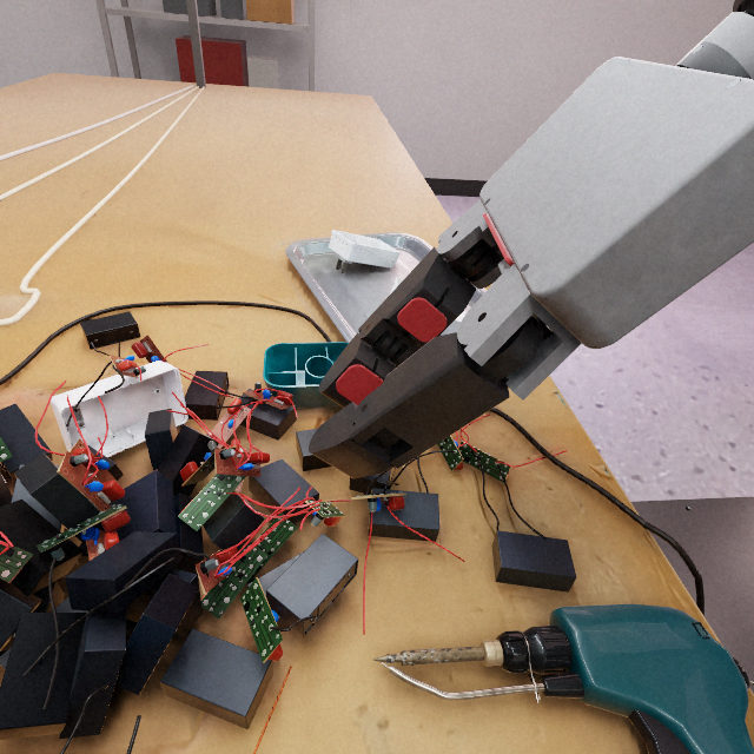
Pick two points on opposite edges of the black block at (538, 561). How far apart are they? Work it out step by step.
Real size ~ 5.0 cm
Edge pixels: (492, 555), (573, 566)
Size in the image = sqrt((573 - 492)**2 + (566 - 555)**2) = 82 px
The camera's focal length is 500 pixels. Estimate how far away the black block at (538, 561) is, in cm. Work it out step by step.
Depth = focal length * real size / size in the image = 500 * 5.0 / 82 = 30.5 cm
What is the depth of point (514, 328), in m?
0.240
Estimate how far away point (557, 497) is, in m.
0.386
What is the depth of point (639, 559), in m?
0.347
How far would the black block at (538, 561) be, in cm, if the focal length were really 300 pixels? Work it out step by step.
Depth = focal length * real size / size in the image = 300 * 5.0 / 82 = 18.3 cm
